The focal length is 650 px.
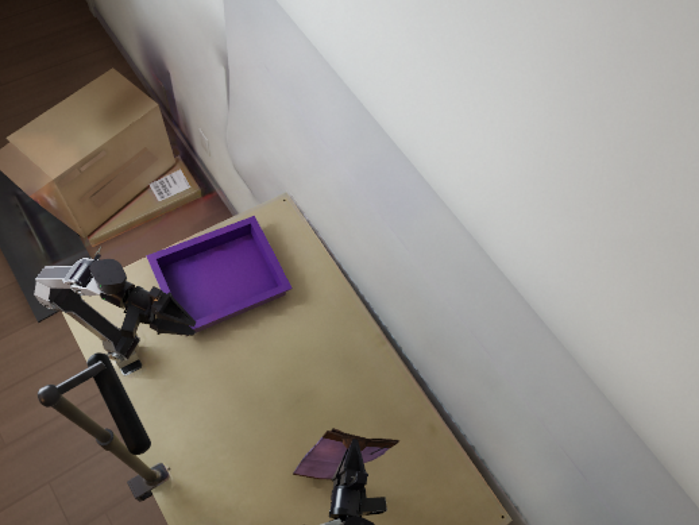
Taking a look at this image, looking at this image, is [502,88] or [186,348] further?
[186,348]

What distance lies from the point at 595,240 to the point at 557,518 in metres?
0.919

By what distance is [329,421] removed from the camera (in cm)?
184.3

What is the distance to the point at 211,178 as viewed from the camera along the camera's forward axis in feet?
9.881

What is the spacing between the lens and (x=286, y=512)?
5.654 feet

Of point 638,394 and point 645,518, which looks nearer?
point 638,394

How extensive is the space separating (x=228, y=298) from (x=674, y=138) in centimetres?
142.6

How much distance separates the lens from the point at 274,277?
6.605ft

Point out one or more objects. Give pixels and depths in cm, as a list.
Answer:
- tub (197, 278): 199.6 cm
- flat carton (154, 197): 293.1 cm
- tall carton (74, 176): 249.7 cm
- purple cloth (335, 444): 134.0 cm

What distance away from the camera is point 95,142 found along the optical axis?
2.536 metres

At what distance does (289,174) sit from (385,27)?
0.914 m

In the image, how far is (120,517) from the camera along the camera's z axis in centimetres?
238.6

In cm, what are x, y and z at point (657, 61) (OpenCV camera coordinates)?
(37.1, -24.2, 77.3)

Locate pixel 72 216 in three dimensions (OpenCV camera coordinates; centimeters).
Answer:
(-111.3, -18.4, 265.2)

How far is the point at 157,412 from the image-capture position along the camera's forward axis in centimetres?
180.7

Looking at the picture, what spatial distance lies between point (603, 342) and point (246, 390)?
3.487 ft

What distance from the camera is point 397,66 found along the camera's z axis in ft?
4.145

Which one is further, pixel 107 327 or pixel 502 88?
pixel 107 327
